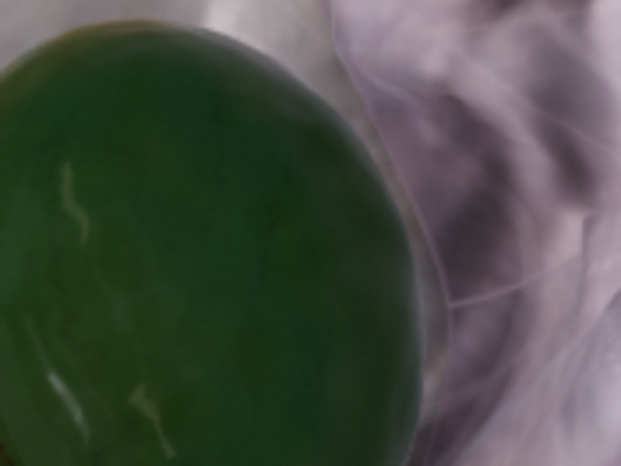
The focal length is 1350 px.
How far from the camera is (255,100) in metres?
0.147

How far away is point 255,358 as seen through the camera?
0.132m

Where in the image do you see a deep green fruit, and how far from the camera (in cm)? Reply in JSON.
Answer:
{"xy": [160, 266], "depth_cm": 13.1}

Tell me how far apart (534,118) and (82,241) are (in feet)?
0.217

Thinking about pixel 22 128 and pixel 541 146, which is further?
pixel 541 146

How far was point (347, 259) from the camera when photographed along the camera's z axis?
143 millimetres

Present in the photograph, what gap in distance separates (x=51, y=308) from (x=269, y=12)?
93 mm

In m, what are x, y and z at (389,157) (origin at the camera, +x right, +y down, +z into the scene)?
(0.012, -0.011, 0.200)

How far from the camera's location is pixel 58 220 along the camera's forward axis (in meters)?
0.132

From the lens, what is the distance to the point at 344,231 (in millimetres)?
144

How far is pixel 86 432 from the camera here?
128 millimetres

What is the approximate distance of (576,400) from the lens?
0.485ft

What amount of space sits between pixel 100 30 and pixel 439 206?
2.43 inches

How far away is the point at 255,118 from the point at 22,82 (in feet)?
0.083

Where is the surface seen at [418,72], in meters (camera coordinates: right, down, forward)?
(0.015, -0.022, 0.184)

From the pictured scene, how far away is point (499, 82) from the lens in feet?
0.569

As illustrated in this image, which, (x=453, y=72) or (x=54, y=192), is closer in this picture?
(x=54, y=192)
